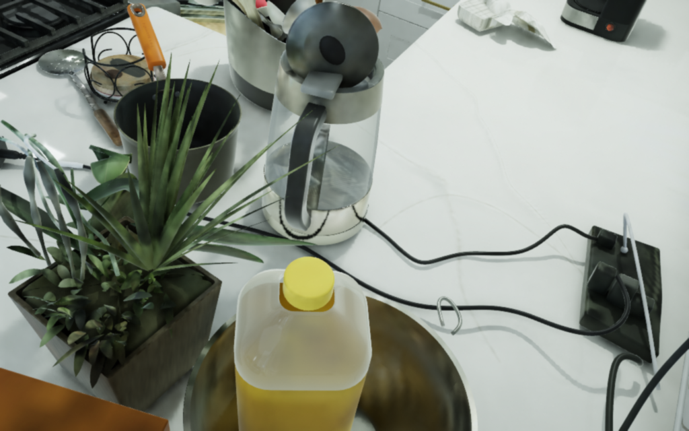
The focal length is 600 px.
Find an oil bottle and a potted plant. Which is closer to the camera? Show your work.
Oil bottle: at (282, 324), depth: about 45.8 cm
Potted plant: at (127, 298), depth: about 54.1 cm
Comparison: 45.8 < 54.1
Closer: oil bottle
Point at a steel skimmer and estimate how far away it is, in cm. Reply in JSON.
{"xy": [52, 56], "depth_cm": 107.2}
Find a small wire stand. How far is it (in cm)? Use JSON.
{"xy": [88, 81], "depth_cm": 99.6}
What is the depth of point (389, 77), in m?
1.18
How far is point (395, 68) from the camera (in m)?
1.21
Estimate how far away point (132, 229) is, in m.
0.64
